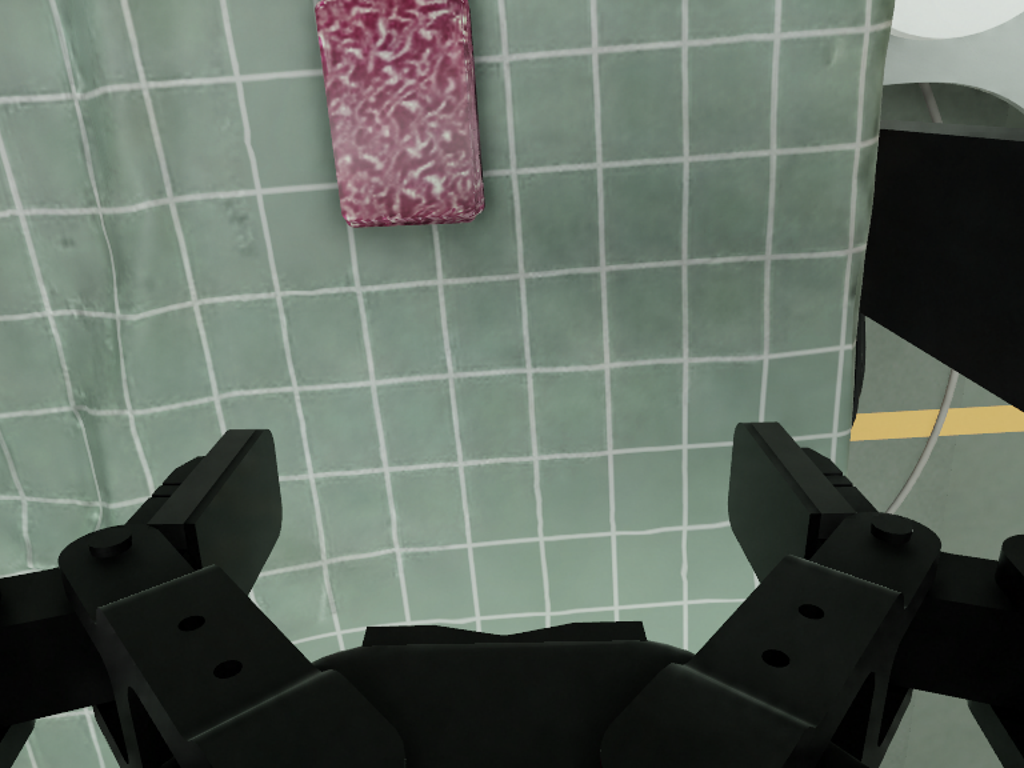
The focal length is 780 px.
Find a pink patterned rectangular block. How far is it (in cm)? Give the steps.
Position in the image: (414, 44)
Endpoints: (329, 114), (475, 103)
Apparent size = √((475 − 329)² + (114 − 103)²) = 146 px
Real size ≈ 6.1 cm
Distance from the camera = focal length × real size / apparent size = 780 × 6.1 / 146 = 32.6 cm
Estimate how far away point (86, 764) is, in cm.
46.3
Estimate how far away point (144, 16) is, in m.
0.319
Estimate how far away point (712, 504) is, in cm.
41.1
